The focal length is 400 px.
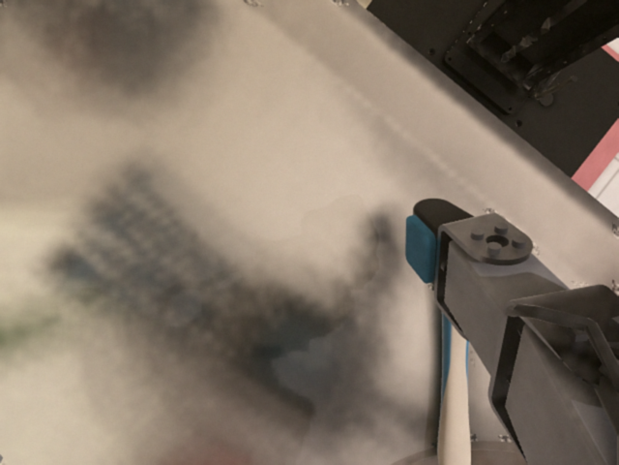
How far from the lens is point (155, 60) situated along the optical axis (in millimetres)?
195

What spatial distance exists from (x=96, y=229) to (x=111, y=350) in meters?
0.060

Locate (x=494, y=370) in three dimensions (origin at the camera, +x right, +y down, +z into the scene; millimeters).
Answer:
(50, 38, 109)

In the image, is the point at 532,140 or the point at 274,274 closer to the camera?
the point at 274,274

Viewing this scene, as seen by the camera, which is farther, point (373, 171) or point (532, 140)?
point (532, 140)

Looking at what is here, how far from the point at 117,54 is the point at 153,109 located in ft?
0.102

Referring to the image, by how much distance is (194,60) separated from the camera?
19.6 centimetres

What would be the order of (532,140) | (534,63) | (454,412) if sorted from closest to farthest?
(454,412)
(534,63)
(532,140)

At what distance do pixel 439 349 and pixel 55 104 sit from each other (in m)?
0.225

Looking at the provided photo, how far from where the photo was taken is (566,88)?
778 millimetres

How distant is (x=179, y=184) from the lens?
197 millimetres

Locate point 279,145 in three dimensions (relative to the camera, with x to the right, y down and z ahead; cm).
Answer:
(-1.5, -4.3, 19.8)

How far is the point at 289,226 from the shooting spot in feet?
0.655

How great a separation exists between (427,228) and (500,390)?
0.055 metres

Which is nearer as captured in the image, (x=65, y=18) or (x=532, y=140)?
(x=65, y=18)

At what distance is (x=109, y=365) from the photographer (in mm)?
199

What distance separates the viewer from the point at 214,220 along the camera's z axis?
0.651ft

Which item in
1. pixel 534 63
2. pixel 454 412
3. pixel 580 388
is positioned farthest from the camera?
pixel 534 63

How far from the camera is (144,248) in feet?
0.649

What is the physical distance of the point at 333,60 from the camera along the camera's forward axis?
196 millimetres

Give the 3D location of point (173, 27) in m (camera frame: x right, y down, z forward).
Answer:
(-0.066, -0.099, 0.195)

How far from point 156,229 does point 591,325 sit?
17.8cm
